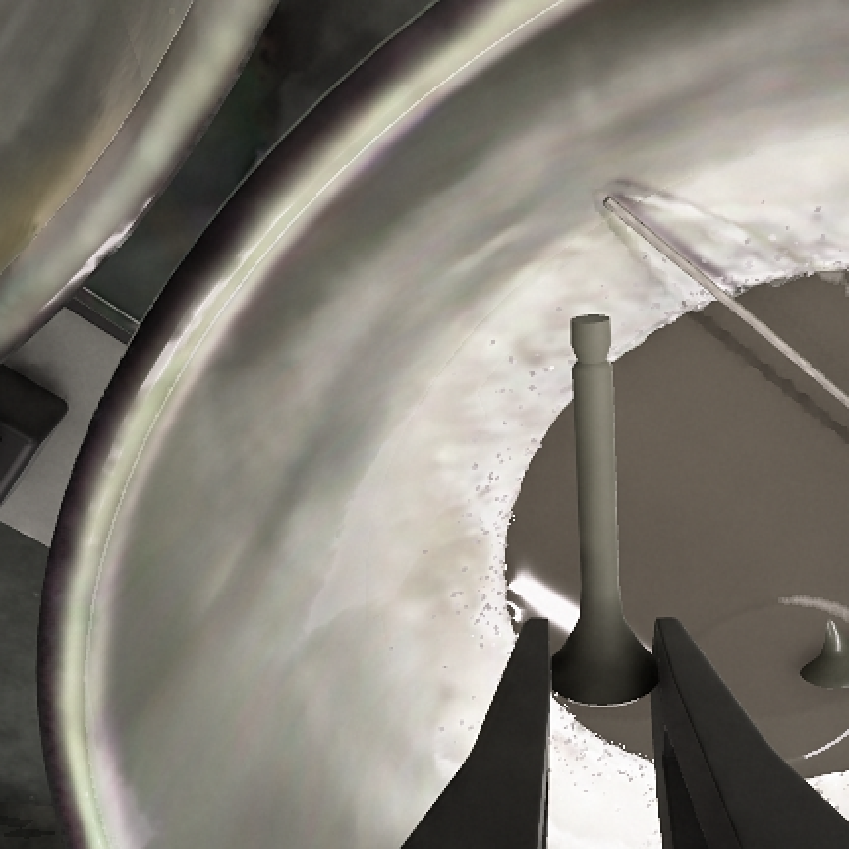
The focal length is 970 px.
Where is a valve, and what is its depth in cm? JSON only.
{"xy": [600, 657], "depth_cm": 12.6}
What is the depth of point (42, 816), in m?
1.503
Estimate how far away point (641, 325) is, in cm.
21.2
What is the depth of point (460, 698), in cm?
25.0
